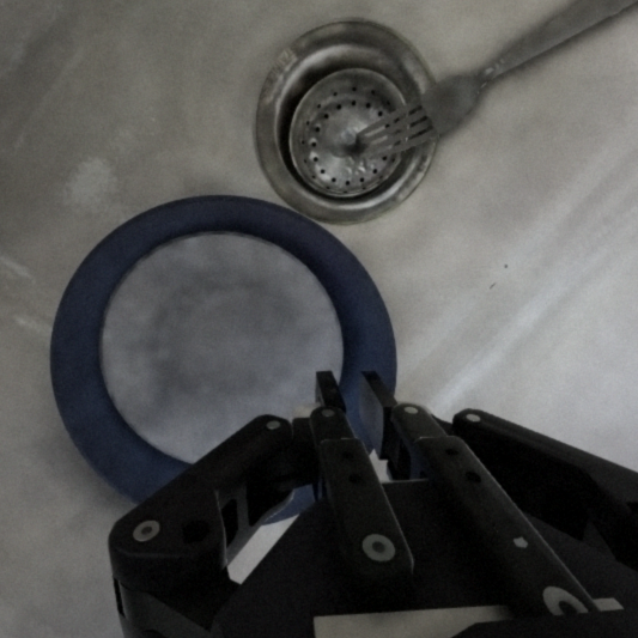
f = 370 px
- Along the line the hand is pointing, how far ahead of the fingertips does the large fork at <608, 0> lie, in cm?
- 7.5 cm.
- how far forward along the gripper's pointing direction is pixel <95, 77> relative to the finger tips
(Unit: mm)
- 100 mm along the approach axis.
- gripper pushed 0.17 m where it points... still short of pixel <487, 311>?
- No.
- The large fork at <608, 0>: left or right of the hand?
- I'd say right.
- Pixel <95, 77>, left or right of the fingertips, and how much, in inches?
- For pixel <95, 77>: 5.3 in to the left.
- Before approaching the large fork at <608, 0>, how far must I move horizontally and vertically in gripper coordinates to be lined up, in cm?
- You'd move 15.2 cm to the right and 19.1 cm up.
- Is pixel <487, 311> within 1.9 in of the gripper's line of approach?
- No.
